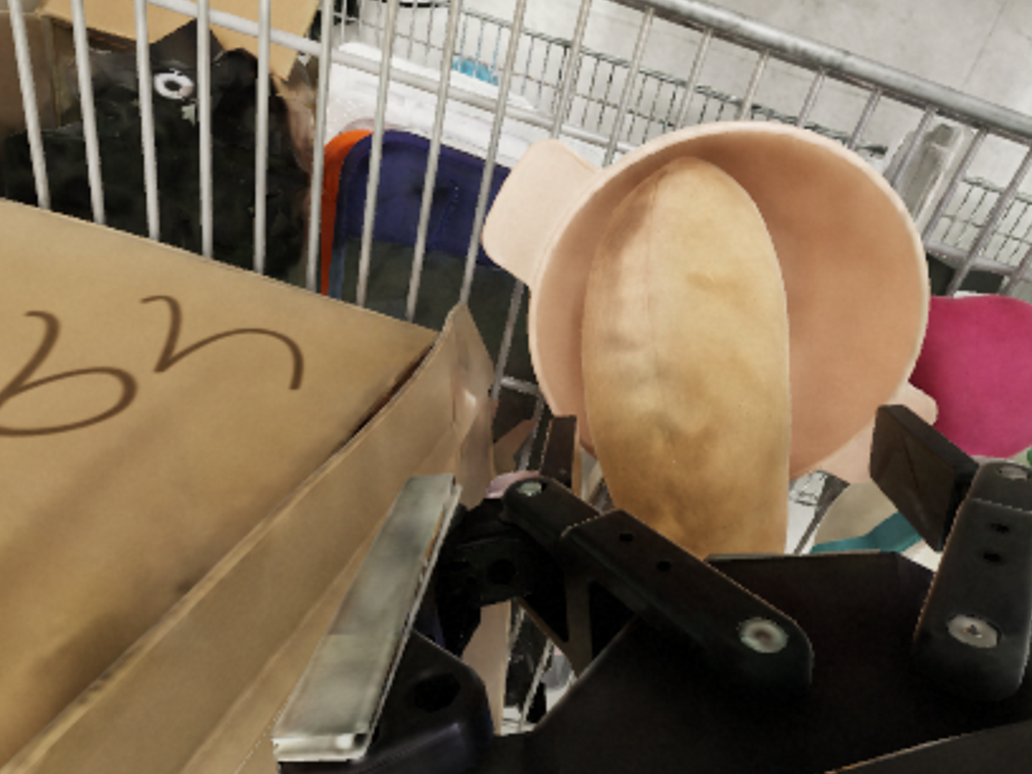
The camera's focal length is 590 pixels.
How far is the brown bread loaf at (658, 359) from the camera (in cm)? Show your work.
Real size ≈ 6.0 cm
Edges: (581, 362), (788, 356)
Size in pixels = √((788 − 581)² + (362 − 356)²) = 207 px
Depth = focal length × real size / size in pixels = 590 × 6.0 / 207 = 17.1 cm
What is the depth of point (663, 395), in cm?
15.9
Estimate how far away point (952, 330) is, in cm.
19.6
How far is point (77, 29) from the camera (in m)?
0.195
